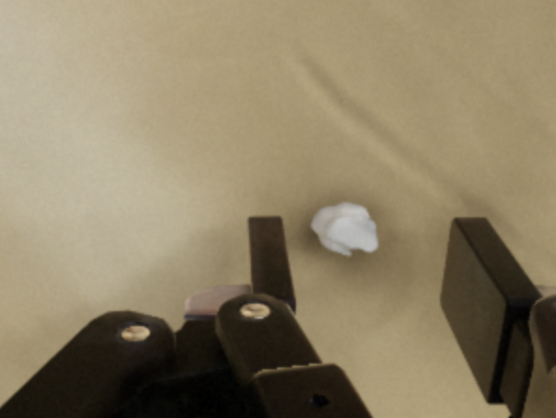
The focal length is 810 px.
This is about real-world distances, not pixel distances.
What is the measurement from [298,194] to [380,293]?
0.032 metres

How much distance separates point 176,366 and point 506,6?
0.328 ft

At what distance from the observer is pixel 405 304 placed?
0.193 metres

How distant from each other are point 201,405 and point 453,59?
0.091 meters

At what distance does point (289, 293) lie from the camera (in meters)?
0.135

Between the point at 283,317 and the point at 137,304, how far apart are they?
0.246 feet

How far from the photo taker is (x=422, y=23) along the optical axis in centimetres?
16.8

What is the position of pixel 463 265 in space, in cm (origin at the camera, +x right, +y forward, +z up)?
(3.6, 16.1, -1.1)

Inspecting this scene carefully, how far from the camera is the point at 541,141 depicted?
17.9 centimetres

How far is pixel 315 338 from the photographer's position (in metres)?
0.196

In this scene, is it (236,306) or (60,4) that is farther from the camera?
(60,4)

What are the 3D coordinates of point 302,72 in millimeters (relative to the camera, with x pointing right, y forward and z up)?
(5, 170, 28)

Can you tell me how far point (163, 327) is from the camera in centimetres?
11.9

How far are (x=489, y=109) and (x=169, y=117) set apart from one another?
0.067 m

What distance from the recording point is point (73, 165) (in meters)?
0.175

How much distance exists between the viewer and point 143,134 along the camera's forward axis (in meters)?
0.173

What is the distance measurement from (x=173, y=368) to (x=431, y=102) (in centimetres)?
8.7

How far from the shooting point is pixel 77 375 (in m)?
0.107

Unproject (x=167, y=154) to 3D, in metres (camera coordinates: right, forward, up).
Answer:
(-0.024, 0.175, 0.012)
